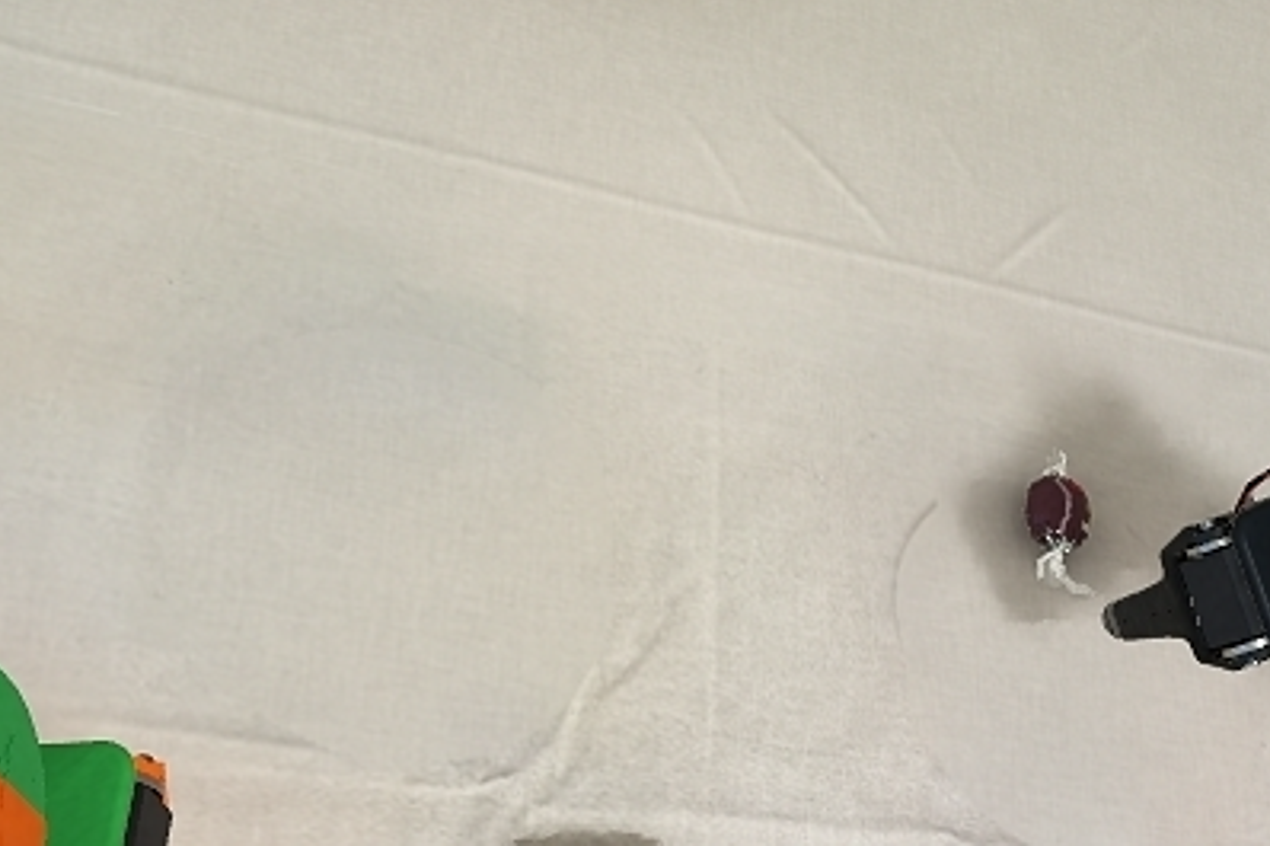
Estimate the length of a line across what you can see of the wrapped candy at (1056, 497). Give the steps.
Actual size ≈ 5.6 cm
Edges: (1055, 450), (1060, 587)
Size in the image = sqrt((1060 - 1055)^2 + (587 - 450)^2) = 137 px
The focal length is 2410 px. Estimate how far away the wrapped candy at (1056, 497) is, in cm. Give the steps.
Distance from the camera = focal length * actual size / size in the image = 2410 * 5.6 / 137 = 98.5 cm
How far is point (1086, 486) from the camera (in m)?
0.95
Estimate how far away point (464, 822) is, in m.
0.75
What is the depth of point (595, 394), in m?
0.86
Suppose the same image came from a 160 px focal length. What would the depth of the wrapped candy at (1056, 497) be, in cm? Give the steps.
Distance from the camera = focal length * actual size / size in the image = 160 * 5.6 / 137 = 6.5 cm
